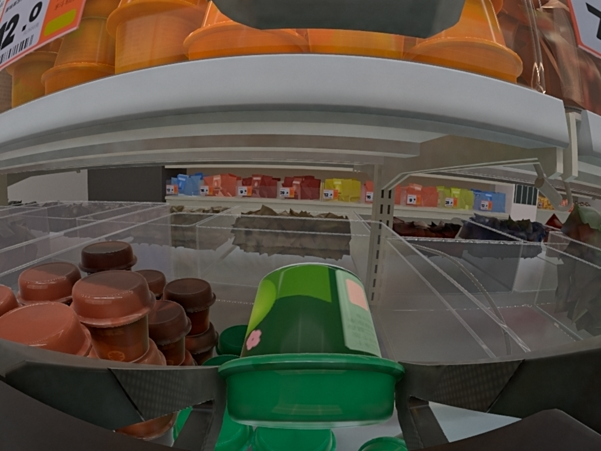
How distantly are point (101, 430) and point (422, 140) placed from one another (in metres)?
0.28

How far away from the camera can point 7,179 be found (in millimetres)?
556

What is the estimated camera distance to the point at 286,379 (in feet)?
0.21

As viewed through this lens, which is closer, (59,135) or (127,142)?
(59,135)

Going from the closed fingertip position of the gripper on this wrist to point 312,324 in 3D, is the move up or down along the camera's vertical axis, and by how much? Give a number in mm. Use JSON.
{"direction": "up", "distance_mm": 25}

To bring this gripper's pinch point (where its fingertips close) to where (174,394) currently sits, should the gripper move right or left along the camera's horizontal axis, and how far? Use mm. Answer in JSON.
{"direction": "left", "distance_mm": 29}

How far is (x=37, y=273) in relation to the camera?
146 millimetres

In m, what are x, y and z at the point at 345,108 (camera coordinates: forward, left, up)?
(0.088, -0.014, 0.037)

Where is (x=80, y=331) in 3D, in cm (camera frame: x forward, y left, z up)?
(10.8, 10.7, -5.1)

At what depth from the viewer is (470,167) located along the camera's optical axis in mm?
184

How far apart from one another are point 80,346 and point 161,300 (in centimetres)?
14.3

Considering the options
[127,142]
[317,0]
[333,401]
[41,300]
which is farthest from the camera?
[127,142]

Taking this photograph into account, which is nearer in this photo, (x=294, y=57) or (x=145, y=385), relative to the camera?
(x=145, y=385)

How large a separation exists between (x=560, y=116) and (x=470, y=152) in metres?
0.08

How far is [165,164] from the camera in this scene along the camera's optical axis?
2.798 ft

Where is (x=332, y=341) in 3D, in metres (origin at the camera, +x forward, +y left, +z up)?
(0.073, -0.008, -0.031)

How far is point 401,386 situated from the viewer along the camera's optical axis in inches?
3.07

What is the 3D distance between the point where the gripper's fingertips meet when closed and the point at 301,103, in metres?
0.09

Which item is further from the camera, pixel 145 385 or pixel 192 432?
pixel 192 432

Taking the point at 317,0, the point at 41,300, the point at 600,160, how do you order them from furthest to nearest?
the point at 41,300 → the point at 600,160 → the point at 317,0

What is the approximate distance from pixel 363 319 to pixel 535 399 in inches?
2.31

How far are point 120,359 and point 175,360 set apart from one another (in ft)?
0.27

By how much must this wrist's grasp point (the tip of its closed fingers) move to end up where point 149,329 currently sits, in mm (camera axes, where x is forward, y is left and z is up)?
(112, 121, -30)

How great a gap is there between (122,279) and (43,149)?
11.05 inches

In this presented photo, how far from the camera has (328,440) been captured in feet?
0.51

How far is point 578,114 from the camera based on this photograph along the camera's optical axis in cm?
8.4

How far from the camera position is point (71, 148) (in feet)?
0.97
